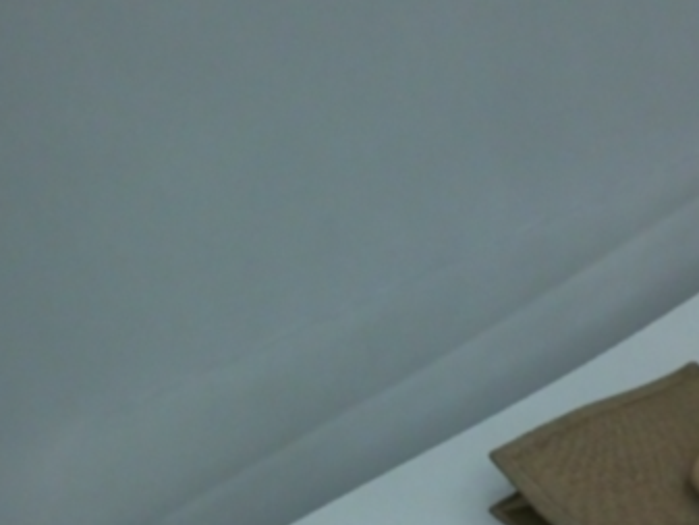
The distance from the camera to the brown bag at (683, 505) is one thousand sixty-six millimetres.
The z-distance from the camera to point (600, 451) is one thousand one hundred thirty-six millimetres.
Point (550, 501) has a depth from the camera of one thousand eighty-eight millimetres.
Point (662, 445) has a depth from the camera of one thousand one hundred thirty-eight millimetres.
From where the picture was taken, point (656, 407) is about one thousand one hundred eighty-seven millimetres away.
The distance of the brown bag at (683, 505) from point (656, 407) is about one hundred forty-one millimetres.
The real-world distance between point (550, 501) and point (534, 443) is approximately seventy-four millimetres.
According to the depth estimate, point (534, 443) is one thousand one hundred forty-seven millimetres from the camera.
